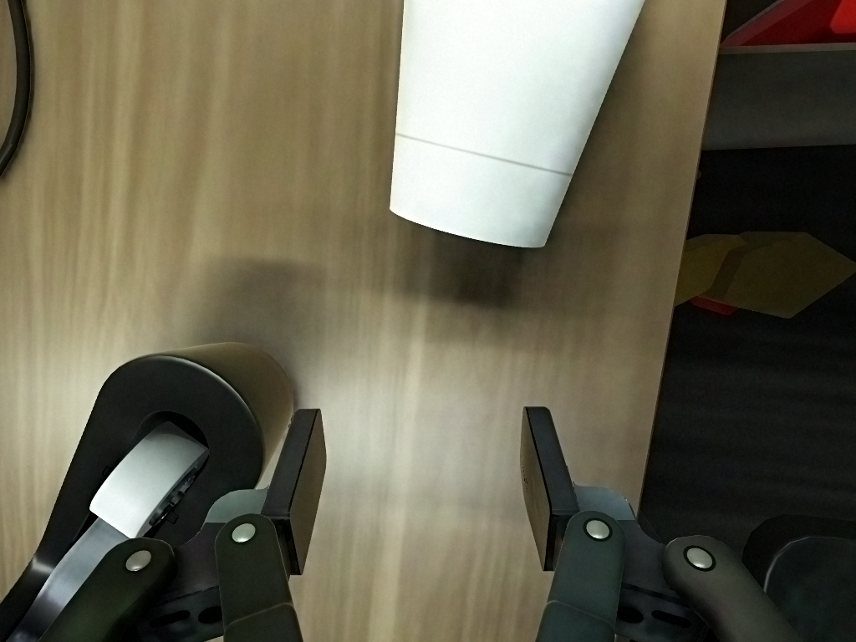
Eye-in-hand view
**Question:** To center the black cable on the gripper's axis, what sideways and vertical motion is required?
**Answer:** left by 171 mm; up by 69 mm

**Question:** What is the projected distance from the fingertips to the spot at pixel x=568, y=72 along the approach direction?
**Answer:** ~56 mm

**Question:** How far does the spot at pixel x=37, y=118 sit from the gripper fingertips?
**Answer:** ~221 mm

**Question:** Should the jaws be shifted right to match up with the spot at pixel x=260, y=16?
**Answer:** no

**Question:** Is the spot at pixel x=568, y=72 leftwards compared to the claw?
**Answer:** no

